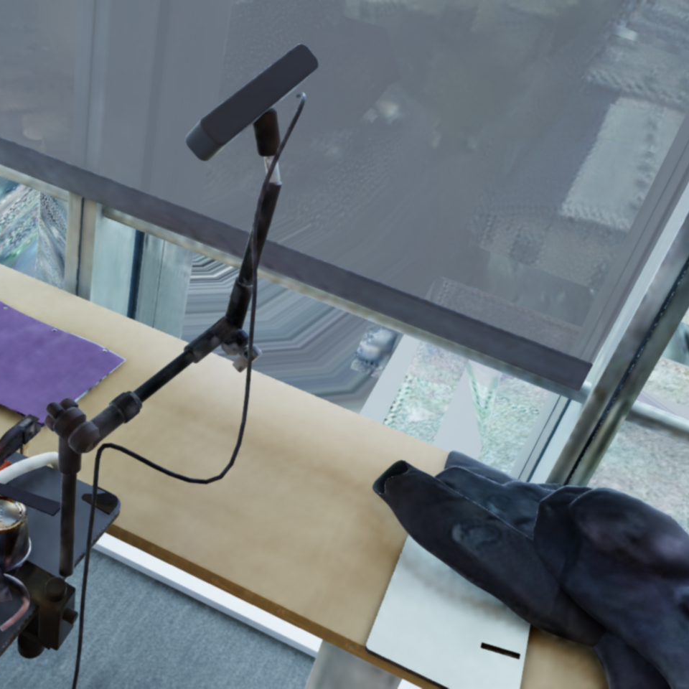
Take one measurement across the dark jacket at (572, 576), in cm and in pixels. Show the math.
Actual size ~ 24.4 cm
Edge pixels: (535, 626), (633, 496)
Size in pixels = sqrt((633 - 535)**2 + (626 - 496)**2) = 163 px
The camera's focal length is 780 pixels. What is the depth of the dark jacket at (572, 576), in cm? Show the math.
Depth = focal length * actual size / size in pixels = 780 * 24.4 / 163 = 116.8 cm
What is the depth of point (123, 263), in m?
1.677
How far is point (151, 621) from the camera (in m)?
1.823
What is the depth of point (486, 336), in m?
1.292
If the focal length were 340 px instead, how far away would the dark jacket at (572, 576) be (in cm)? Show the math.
Depth = focal length * actual size / size in pixels = 340 * 24.4 / 163 = 50.9 cm
